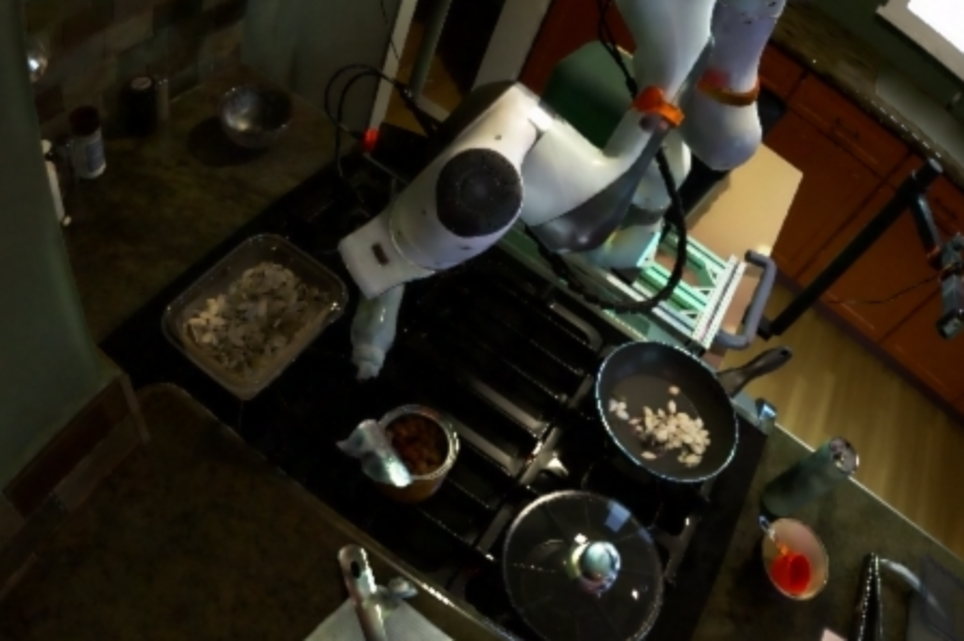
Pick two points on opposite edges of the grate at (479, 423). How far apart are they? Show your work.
Real size ≈ 21.2 cm
Edge pixels: (387, 357), (529, 460)
Size in the image = √((529 − 387)² + (460 − 357)²) = 175 px
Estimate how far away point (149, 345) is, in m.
0.714
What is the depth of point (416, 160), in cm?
66.8
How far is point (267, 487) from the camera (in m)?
0.550
